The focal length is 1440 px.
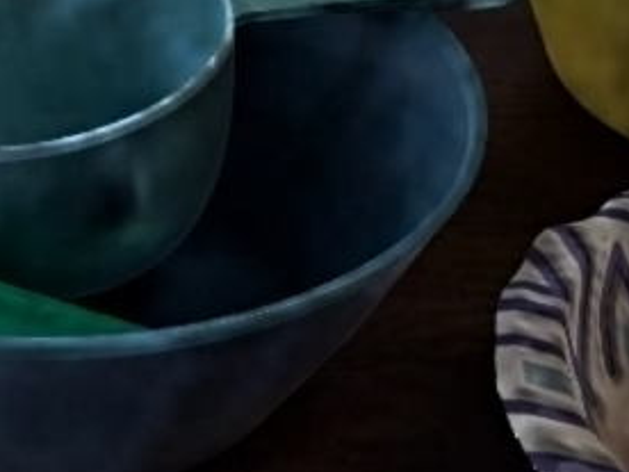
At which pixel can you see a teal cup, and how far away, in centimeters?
(110,160), 28.4 centimeters

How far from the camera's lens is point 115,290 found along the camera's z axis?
1.103ft

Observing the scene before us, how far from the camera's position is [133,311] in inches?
13.02

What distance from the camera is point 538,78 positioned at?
17.58 inches

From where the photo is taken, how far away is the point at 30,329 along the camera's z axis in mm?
276

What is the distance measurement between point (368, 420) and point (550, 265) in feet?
0.167

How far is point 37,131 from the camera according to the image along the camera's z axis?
14.36 inches

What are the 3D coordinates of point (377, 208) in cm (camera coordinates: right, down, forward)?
(1.4, -0.6, 32.2)

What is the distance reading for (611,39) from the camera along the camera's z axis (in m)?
0.384

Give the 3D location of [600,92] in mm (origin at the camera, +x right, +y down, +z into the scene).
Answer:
(78, -40, 407)

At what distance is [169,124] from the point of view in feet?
0.950

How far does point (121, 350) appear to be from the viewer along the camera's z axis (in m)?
0.223

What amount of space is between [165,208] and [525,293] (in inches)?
3.00

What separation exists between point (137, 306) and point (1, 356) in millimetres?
112
